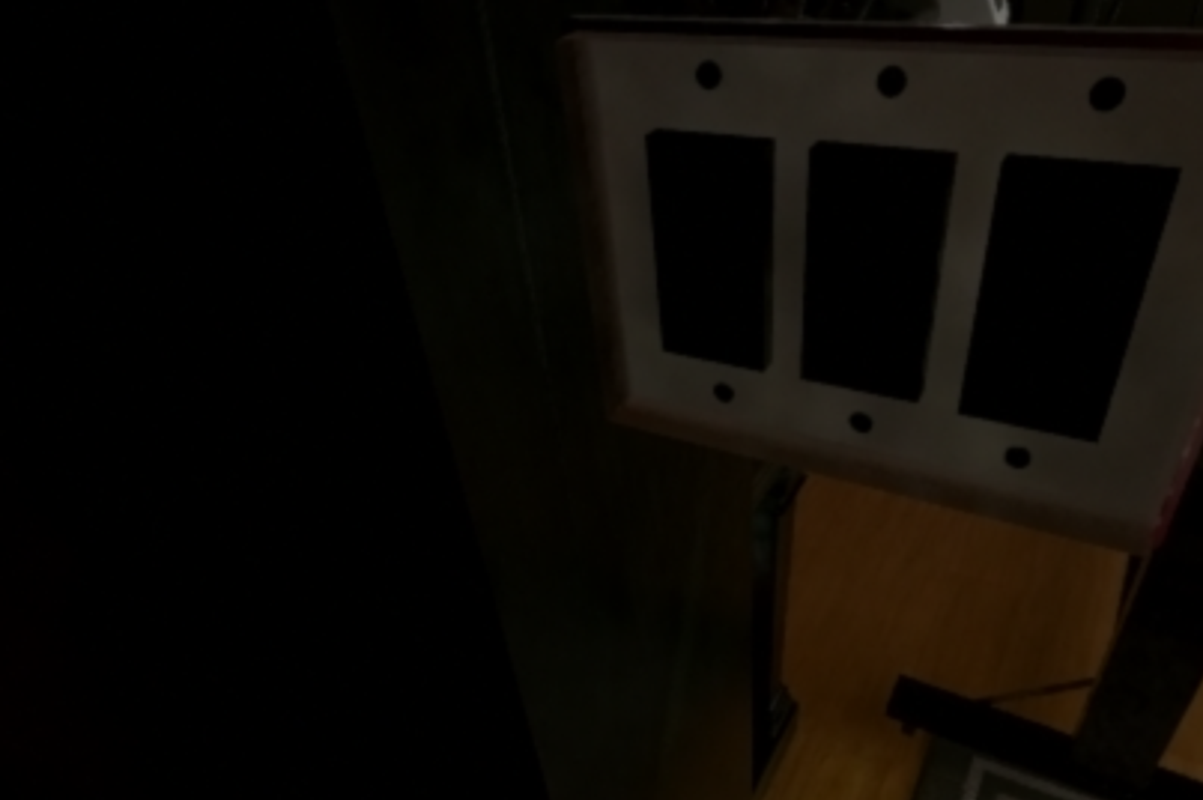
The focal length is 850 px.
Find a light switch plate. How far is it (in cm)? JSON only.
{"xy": [1049, 252], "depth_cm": 19.5}
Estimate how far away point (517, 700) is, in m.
0.555
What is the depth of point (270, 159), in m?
0.372
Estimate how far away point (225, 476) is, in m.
0.589
